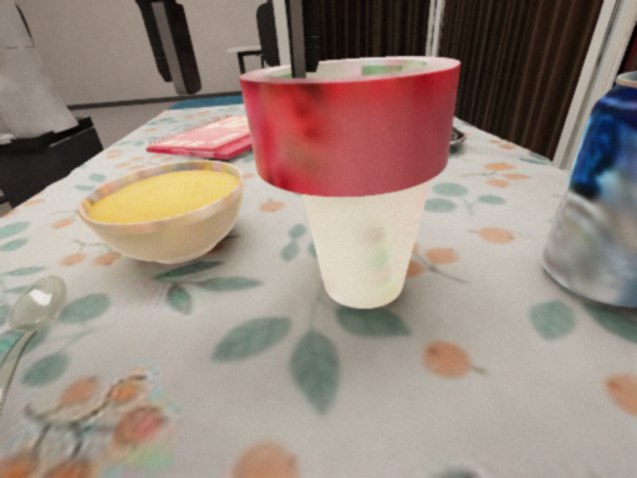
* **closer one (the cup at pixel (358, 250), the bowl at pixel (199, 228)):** the cup
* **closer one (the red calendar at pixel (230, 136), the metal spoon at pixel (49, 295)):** the metal spoon
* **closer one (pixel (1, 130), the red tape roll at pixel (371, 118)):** the red tape roll at pixel (371, 118)
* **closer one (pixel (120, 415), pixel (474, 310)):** pixel (120, 415)
